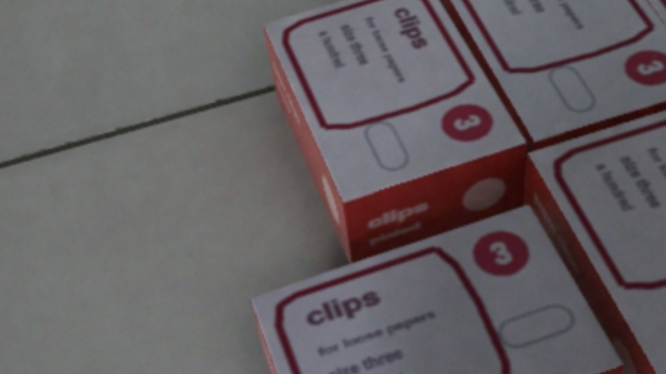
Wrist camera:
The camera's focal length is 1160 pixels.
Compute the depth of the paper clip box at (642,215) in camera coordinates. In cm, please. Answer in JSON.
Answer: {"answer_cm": 20.8}
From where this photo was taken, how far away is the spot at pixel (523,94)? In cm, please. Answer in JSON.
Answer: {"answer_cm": 23.1}
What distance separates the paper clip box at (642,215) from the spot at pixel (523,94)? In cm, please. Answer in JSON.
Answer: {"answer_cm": 3.7}
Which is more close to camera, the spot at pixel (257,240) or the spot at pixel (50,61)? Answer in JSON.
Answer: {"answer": "spot at pixel (257,240)"}
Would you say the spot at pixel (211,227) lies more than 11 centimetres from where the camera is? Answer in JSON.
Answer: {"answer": true}
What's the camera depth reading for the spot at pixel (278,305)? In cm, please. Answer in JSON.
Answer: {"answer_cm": 20.5}
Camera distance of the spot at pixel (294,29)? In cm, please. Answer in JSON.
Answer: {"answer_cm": 25.0}
